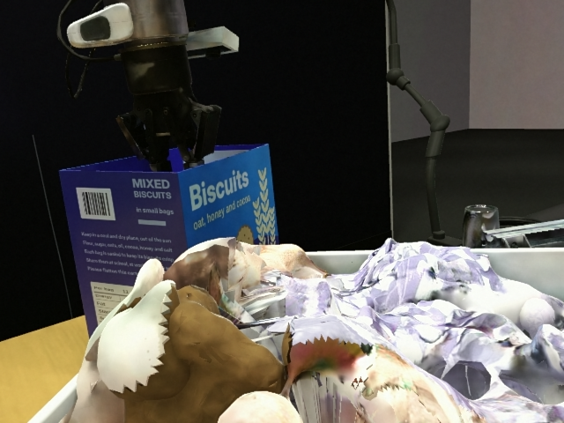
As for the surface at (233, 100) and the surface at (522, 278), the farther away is the surface at (233, 100).
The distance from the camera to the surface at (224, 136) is 237 centimeters.
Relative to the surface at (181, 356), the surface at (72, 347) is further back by 40 centimeters.
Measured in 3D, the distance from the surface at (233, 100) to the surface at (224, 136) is 18 centimeters.
